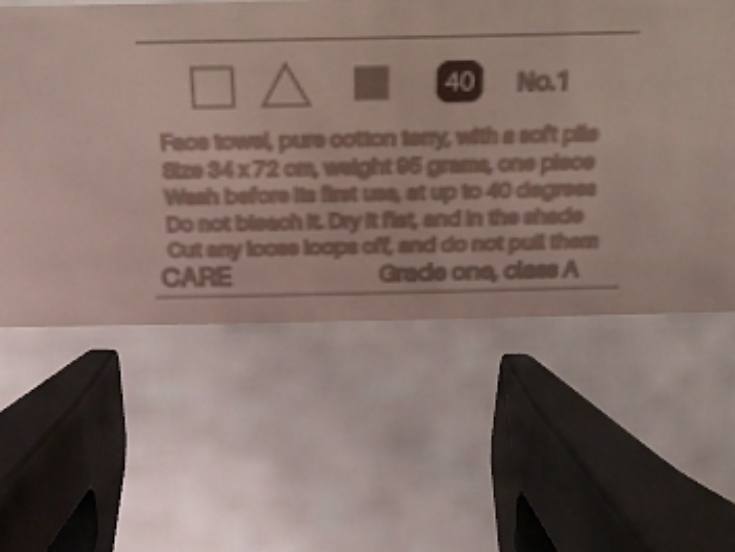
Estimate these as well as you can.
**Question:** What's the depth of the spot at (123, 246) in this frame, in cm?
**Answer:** About 13.3 cm

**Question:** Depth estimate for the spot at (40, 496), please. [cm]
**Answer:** About 8.4 cm

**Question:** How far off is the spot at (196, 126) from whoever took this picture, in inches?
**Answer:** About 5.0 in

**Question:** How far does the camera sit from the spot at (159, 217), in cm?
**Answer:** About 13.1 cm

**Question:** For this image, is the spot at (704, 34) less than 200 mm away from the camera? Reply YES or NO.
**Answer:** YES

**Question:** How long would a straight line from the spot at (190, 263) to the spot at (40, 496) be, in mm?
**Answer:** About 53 mm

